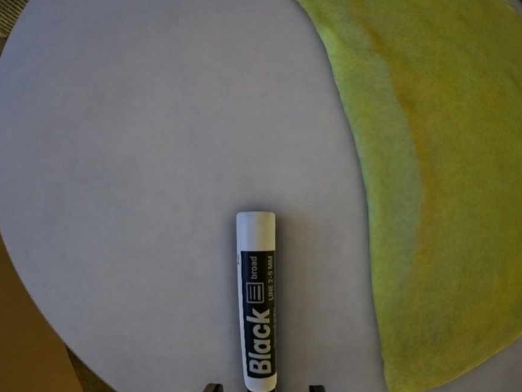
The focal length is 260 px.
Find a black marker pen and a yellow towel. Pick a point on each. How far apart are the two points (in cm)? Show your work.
Black marker pen: pixel (264, 318), depth ≈ 11.2 cm
Yellow towel: pixel (480, 166), depth ≈ 12.6 cm
Offset in the image plane ≈ 15.3 cm
Depth offset = 12.6 − 11.2 = 1.4 cm
Total distance = √(offset in the image plane² + depth offset²) = √(15.3² + 1.4²) = 15.4 cm
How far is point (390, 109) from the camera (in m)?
0.122
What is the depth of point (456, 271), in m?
0.122
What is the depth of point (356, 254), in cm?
13.1
